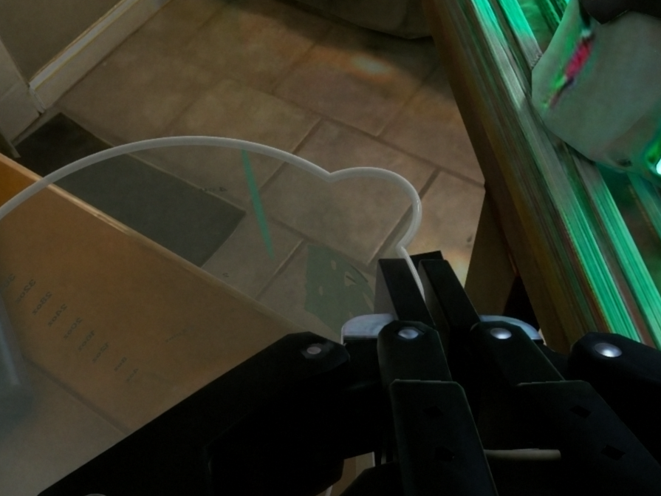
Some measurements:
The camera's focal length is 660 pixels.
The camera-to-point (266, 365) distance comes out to eleven centimetres.
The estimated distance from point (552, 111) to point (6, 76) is one hundred forty-four centimetres.
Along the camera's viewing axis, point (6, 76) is one hundred fifty-four centimetres out.
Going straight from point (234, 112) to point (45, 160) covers forty-six centimetres.
